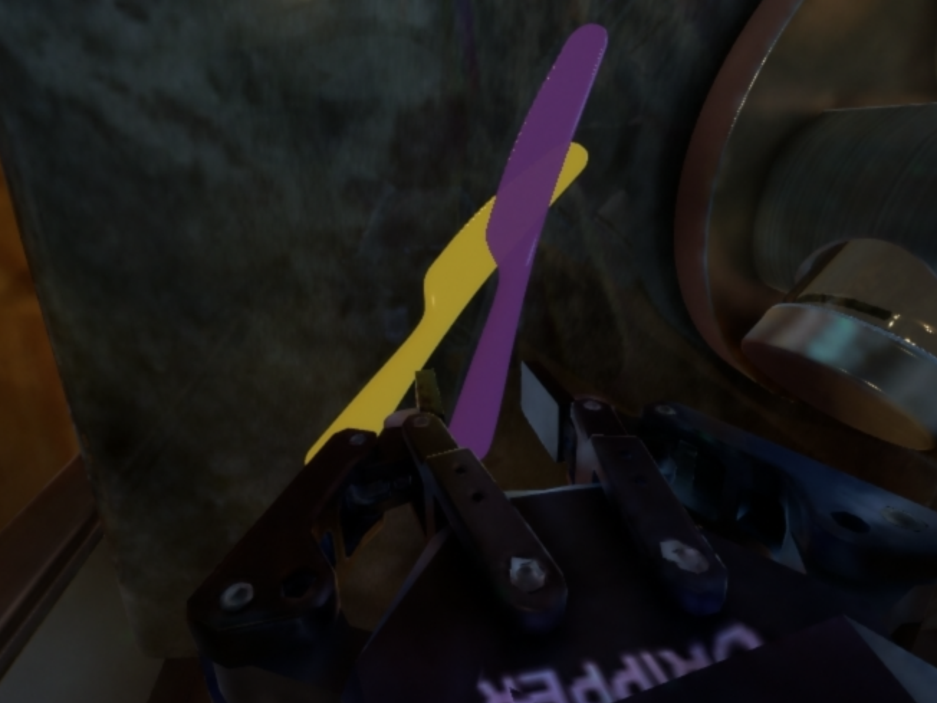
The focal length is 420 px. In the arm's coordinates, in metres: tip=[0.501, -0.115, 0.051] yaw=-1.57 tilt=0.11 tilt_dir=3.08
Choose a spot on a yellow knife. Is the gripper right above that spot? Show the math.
Yellow knife: at (460, 268)
Going straight down, the gripper lands at: (473, 380)
Error right in the image: about -0.004 m
Error up in the image: about 0.047 m
Image right, in the arm's axes = (cos(yaw), sin(yaw)) = (cos(-1.57), sin(-1.57)) = (0.001, -1.000)
Image up, in the arm's axes = (-sin(yaw), cos(yaw)) = (1.000, 0.001)
Move = error right * image right + error up * image up = -0.004 * (0.001, -1.000) + 0.047 * (1.000, 0.001) = (0.047, 0.004) m
New position = tip + move = (0.501, -0.115) + (0.047, 0.004) = (0.548, -0.111) m
Distance to move = sqrt(0.047^2 + 0.004^2) = 0.047 m
Lined up (within 0.02 m)? 0.047 >= 0.02, so no
